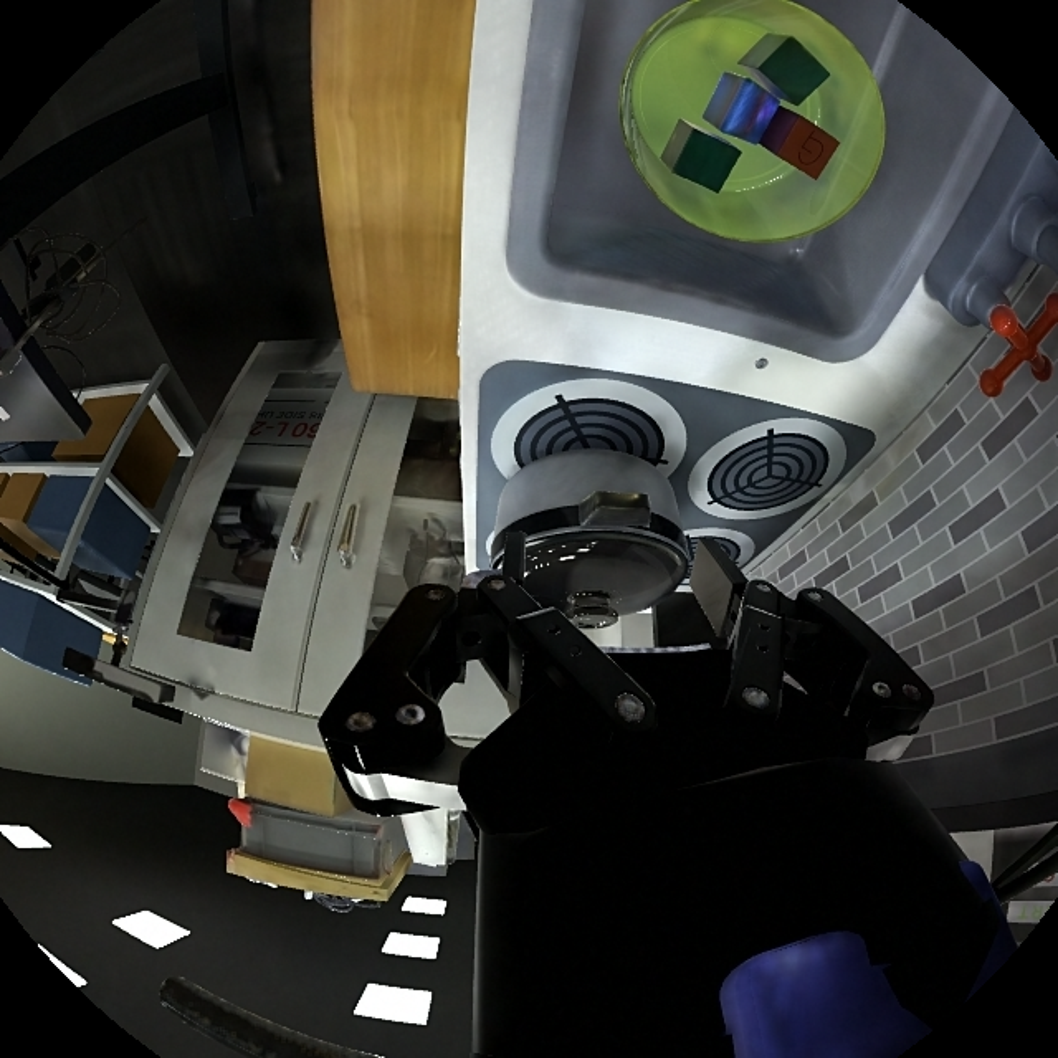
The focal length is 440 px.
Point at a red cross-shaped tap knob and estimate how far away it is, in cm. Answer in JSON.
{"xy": [991, 384], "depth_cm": 10.2}
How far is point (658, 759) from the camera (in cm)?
7.0
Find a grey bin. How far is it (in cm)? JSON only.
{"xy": [291, 843], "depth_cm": 57.6}
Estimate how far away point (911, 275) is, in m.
0.12
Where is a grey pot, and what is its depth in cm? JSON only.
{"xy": [566, 488], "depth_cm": 23.6}
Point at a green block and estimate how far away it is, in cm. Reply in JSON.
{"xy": [703, 154], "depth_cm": 13.4}
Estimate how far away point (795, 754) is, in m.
0.07
